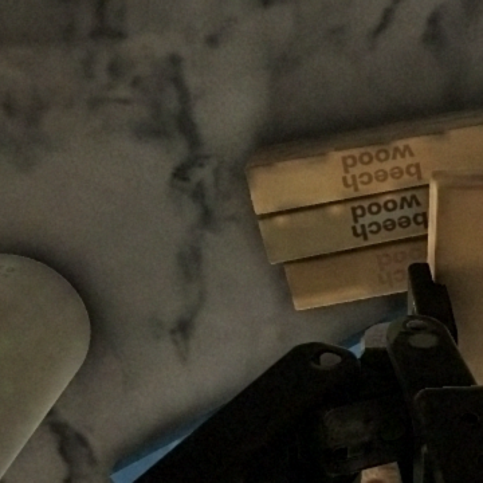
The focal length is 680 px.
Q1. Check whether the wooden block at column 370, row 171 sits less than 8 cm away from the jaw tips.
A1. yes

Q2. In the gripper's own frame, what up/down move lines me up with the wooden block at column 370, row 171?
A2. 2.4 cm up

